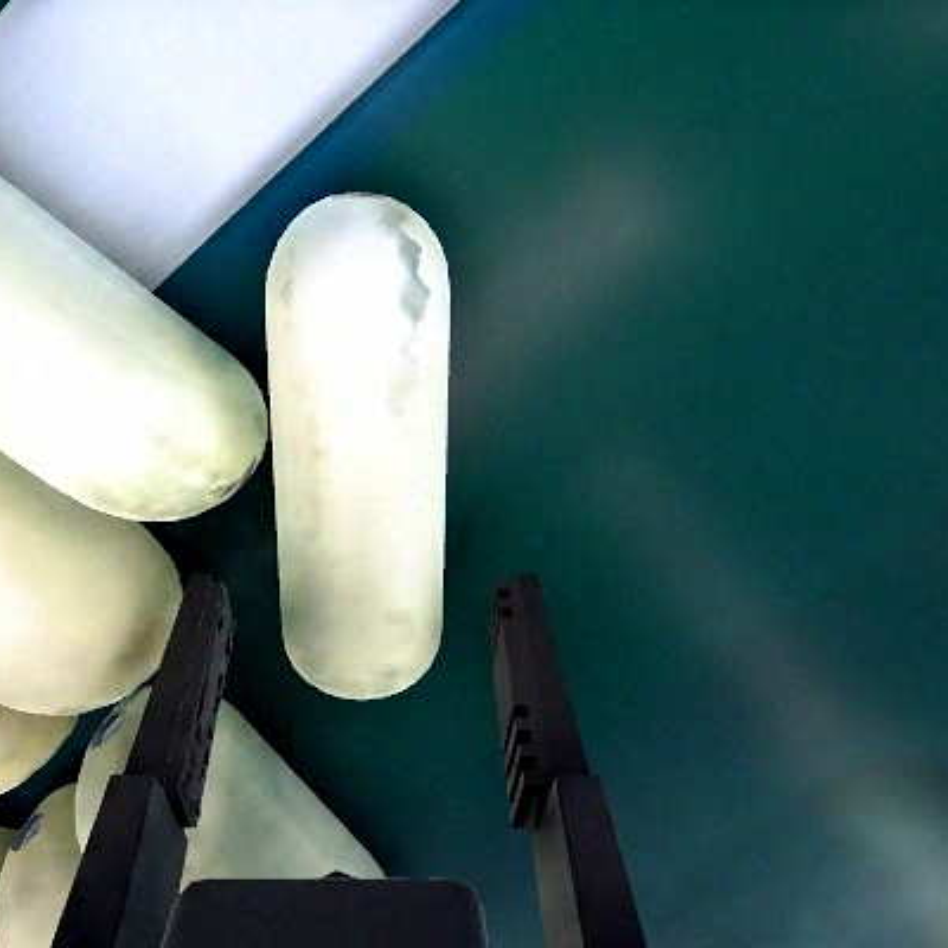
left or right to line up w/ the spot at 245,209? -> Left
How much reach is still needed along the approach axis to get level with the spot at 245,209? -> 5.6cm
